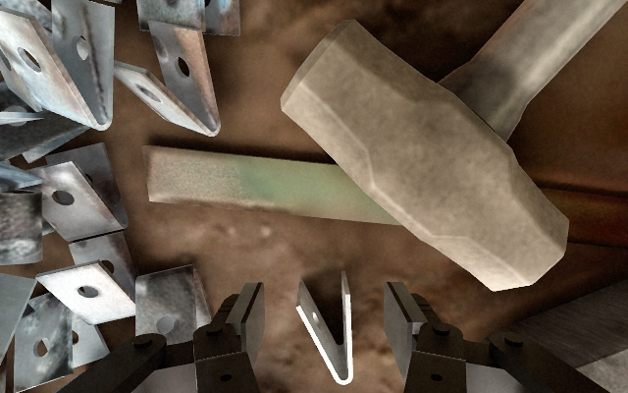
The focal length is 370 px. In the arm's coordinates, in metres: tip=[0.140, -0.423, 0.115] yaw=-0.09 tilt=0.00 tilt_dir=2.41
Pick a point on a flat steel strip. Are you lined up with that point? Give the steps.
Flat steel strip: at (279, 196)
Spot straight below the gripper: (323, 274)
Gap right in the image ≈ -0.022 m
Gap up in the image ≈ 0.041 m
Image right, in the arm's axes = (cos(yaw), sin(yaw)) = (cos(-0.09), sin(-0.09)) = (0.996, -0.090)
Image up, in the arm's axes = (-sin(yaw), cos(yaw)) = (0.090, 0.996)
Move = gap right × image right + gap up × image up = -0.022 × (0.996, -0.090) + 0.041 × (0.090, 0.996) = (-0.018, 0.043) m
Goal = tip + move = (0.140, -0.423) + (-0.018, 0.043) = (0.122, -0.380) m
Distance to move = √((-0.018)² + 0.043²) = 0.047 m
Lined up (within 0.02 m)? 0.047 ≥ 0.02, so no
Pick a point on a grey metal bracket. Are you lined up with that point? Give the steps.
Grey metal bracket: at (330, 349)
Spot straight below the gripper: (323, 274)
Gap right in the image ≈ 0.003 m
Gap up in the image ≈ -0.030 m
Image right, in the arm's axes = (cos(yaw), sin(yaw)) = (cos(-0.09), sin(-0.09)) = (0.996, -0.090)
Image up, in the arm's axes = (-sin(yaw), cos(yaw)) = (0.090, 0.996)
Move = gap right × image right + gap up × image up = 0.003 × (0.996, -0.090) + (-0.030) × (0.090, 0.996) = (0.000, -0.030) m
Goal = tip + move = (0.140, -0.423) + (0.000, -0.030) = (0.140, -0.453) m
Distance to move = √(0.000² + (-0.030)²) = 0.030 m
Lined up (within 0.02 m)? 0.030 ≥ 0.02, so no
